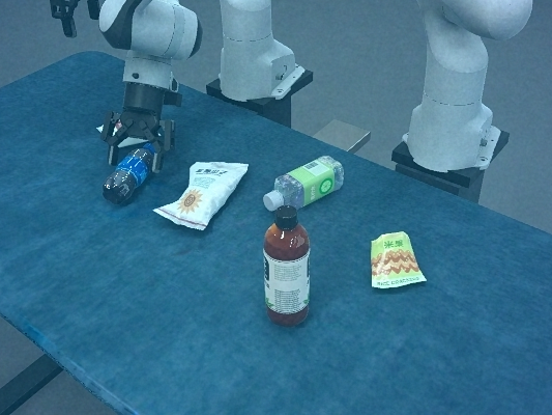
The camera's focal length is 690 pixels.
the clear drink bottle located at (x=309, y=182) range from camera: 1.27 metres
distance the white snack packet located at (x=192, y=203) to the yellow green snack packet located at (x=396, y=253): 0.38 metres
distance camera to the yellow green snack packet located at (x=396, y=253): 1.13 metres
